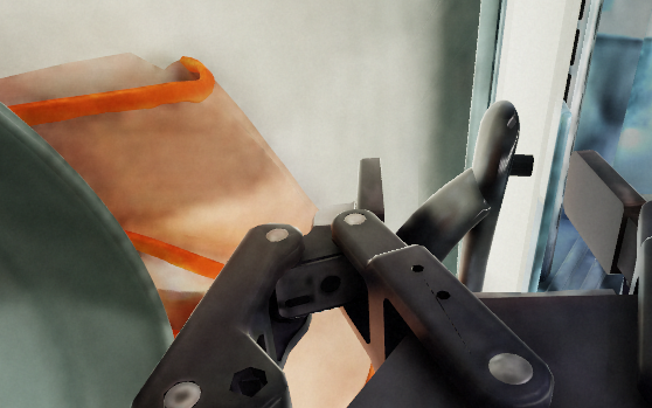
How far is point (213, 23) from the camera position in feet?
0.53

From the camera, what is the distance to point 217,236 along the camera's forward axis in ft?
0.57

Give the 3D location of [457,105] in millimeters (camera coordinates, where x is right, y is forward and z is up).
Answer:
(83, 325, 62)

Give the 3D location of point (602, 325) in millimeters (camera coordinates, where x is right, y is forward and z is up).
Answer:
(48, 89, -21)

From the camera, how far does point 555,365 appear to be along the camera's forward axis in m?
0.08

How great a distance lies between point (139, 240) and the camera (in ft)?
0.45

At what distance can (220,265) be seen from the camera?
0.15m

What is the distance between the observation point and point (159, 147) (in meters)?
0.14

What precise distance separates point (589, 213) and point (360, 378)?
0.16 metres

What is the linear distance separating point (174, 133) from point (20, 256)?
0.05m

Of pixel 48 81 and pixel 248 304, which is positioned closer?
pixel 248 304

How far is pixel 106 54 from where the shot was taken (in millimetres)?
137

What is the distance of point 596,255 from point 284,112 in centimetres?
11.7

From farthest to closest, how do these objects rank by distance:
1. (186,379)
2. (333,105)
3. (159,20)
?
1. (333,105)
2. (159,20)
3. (186,379)

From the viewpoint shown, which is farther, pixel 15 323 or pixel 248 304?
pixel 15 323

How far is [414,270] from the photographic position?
0.10 metres

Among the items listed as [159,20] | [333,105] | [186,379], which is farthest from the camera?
[333,105]

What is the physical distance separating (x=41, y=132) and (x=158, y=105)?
0.03 metres

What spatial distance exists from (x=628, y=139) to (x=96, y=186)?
0.37 meters

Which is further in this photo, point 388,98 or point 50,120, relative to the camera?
point 388,98

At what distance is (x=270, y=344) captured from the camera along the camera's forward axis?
0.351 feet

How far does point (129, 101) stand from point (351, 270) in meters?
0.07

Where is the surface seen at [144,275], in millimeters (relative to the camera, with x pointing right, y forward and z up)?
(-40, 116, -16)
